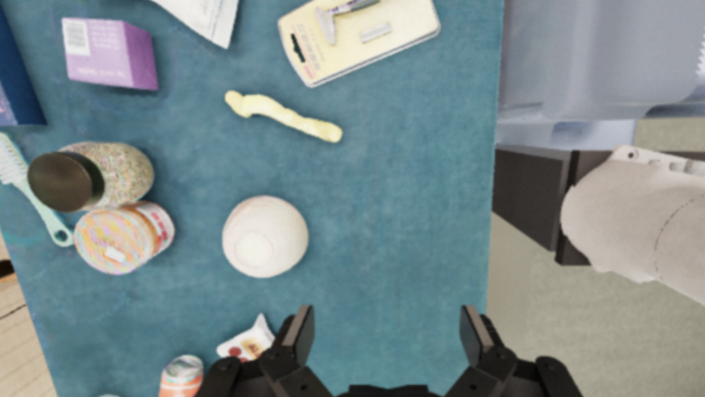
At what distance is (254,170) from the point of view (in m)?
0.459

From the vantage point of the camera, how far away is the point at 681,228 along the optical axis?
26.6cm

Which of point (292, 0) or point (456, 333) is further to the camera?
point (456, 333)

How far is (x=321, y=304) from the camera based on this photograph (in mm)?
497

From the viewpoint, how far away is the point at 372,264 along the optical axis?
47.7 centimetres

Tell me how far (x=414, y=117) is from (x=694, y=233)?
31.7 cm

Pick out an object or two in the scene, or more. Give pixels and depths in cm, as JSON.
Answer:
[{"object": "purple box", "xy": [130, 48], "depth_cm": 39.5}, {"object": "jar", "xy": [126, 187], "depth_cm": 41.0}, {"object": "razor", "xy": [404, 8], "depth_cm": 39.0}]

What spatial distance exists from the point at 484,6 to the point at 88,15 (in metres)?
0.487

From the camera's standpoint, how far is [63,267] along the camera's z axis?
510mm

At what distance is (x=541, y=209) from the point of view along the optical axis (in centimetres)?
47.9

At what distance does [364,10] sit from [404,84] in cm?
9.9

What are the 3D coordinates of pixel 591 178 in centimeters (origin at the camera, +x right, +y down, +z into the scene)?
(32.9, -2.7, 39.7)

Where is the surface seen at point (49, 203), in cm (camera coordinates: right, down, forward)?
(-31.9, 0.8, 37.8)

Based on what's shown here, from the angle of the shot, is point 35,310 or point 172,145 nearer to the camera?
point 172,145

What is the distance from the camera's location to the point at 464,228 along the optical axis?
1.490ft

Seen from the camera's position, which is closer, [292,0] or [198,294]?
[292,0]

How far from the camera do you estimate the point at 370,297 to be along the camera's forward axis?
48.9cm

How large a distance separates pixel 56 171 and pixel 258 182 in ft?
0.659
